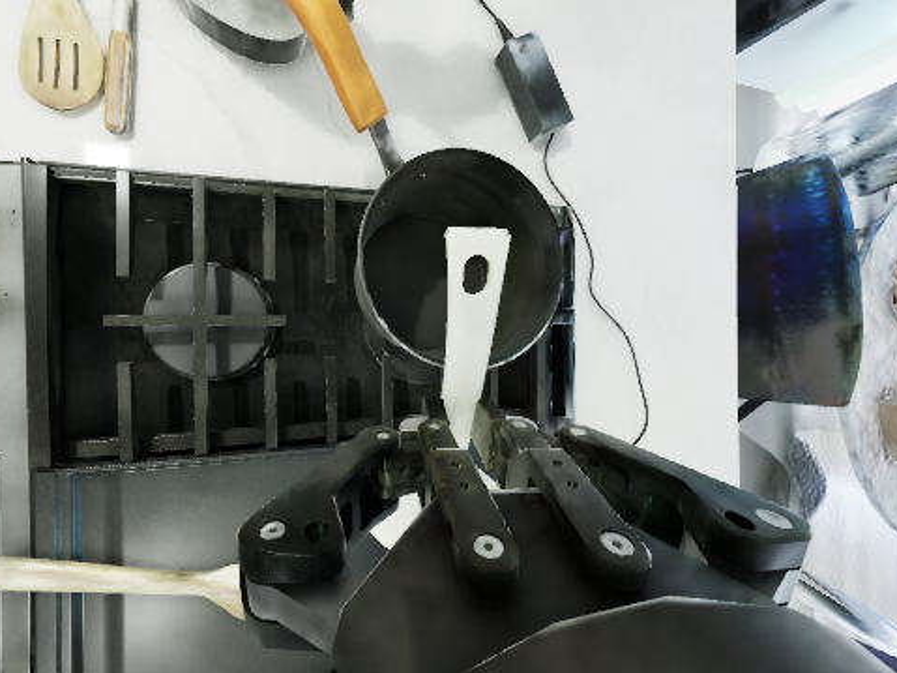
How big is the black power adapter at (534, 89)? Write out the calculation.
Actual size ~ 11.4 cm
Edge pixels: (512, 39), (553, 132)
Size in pixels = sqrt((553 - 512)**2 + (132 - 39)**2) = 102 px
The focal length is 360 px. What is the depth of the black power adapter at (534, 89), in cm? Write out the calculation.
Depth = focal length * actual size / size in pixels = 360 * 11.4 / 102 = 40.2 cm
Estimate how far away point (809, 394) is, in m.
0.605
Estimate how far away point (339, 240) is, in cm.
41.2
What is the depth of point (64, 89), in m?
0.322
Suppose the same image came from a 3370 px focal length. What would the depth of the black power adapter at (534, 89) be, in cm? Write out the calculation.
Depth = focal length * actual size / size in pixels = 3370 * 11.4 / 102 = 376.6 cm
